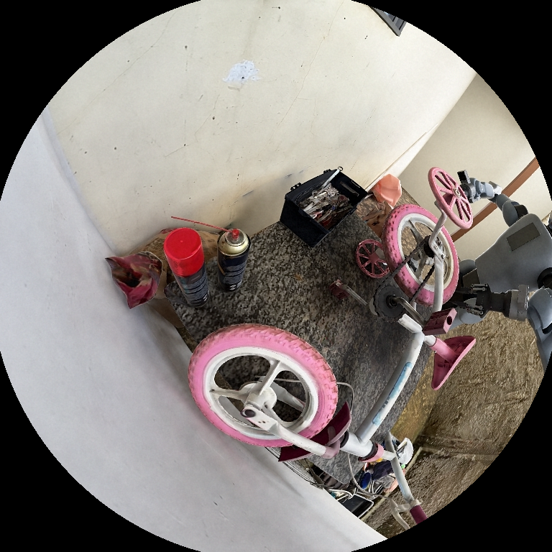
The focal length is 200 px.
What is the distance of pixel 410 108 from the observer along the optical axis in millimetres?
802

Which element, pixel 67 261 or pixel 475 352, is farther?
pixel 475 352

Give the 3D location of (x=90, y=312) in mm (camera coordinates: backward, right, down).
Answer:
(-164, -231, 45)

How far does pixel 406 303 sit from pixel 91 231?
657 millimetres

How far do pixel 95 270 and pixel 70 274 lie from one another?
119mm

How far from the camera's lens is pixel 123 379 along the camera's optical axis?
156mm

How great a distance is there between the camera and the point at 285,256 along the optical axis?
51.0 centimetres

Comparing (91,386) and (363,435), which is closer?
(91,386)

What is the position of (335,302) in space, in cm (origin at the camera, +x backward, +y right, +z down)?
(-49.0, 15.3, 7.0)

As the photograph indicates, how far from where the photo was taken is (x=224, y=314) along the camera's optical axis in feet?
1.337

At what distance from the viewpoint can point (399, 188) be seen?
1.706 m

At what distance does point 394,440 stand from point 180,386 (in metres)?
1.463

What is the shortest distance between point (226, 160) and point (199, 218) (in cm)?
23.6

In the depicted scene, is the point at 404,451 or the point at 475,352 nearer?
the point at 404,451

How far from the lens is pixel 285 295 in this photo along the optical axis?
1.522ft

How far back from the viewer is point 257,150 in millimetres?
550

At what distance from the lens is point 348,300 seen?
1.655 feet
